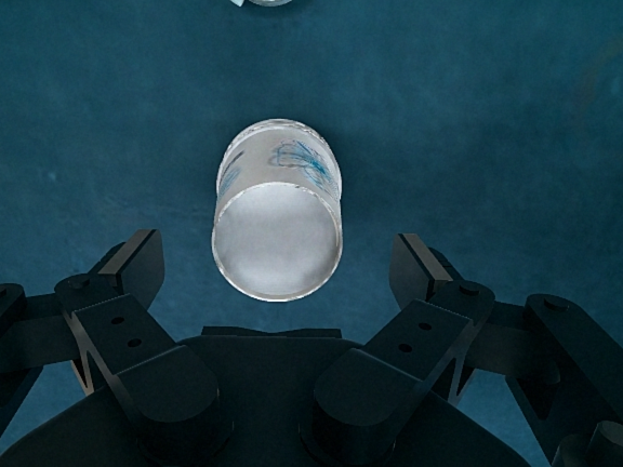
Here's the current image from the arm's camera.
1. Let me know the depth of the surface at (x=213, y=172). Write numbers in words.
Two hundred forty-seven millimetres.
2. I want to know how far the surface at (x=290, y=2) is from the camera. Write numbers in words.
Two hundred fifteen millimetres.
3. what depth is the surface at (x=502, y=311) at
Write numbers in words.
One hundred seven millimetres.
